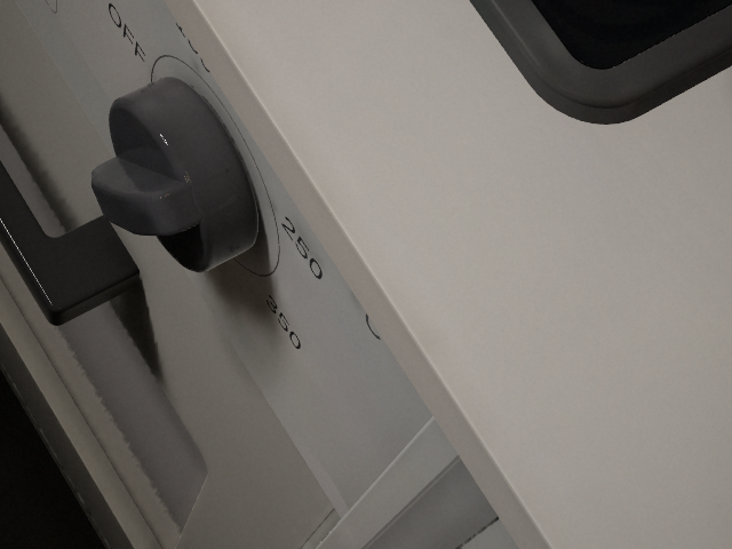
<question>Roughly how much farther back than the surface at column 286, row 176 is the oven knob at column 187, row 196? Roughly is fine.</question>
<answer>approximately 0.04 m</answer>
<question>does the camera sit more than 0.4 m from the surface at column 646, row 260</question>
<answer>no</answer>
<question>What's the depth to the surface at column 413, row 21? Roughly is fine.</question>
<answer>approximately 0.25 m</answer>
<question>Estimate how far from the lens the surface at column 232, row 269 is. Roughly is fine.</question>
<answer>approximately 0.33 m</answer>
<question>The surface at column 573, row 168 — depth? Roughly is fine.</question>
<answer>approximately 0.25 m</answer>
